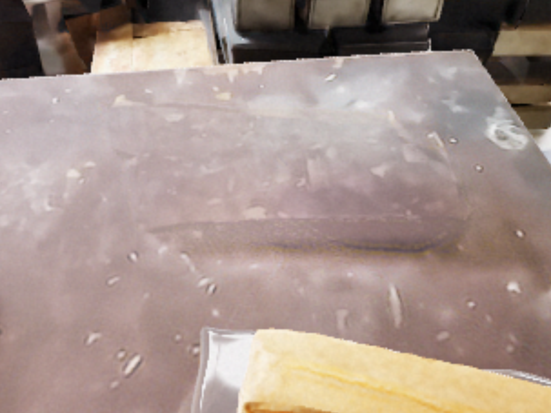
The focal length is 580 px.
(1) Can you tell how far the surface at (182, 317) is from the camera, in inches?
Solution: Around 11.5 inches
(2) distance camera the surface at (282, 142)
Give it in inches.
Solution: Around 14.8 inches
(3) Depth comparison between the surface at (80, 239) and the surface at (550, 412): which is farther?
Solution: The surface at (80, 239)
